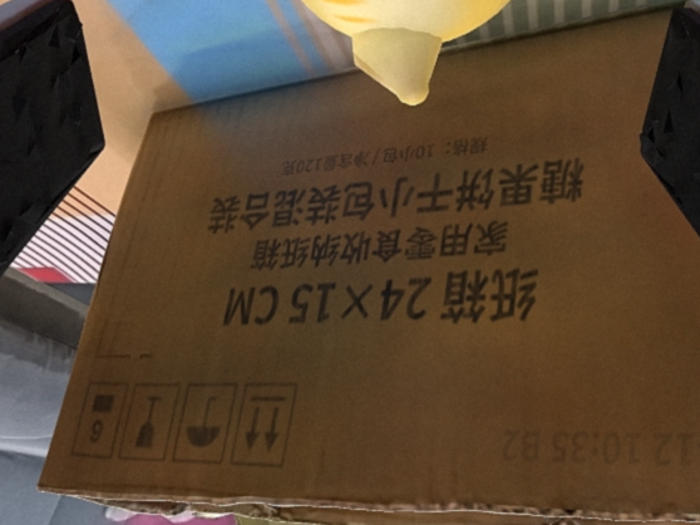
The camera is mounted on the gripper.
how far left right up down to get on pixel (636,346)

right: 6.4 centimeters, down: 8.4 centimeters

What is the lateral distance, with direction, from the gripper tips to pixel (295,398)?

left: 2.5 centimeters

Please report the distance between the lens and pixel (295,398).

around 19.2 centimeters

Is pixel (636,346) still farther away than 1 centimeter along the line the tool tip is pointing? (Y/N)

Y

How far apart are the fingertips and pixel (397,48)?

around 2.7 centimeters

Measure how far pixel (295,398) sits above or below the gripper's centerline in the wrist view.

down: 11.6 centimeters

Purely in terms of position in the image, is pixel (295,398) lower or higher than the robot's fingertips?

lower

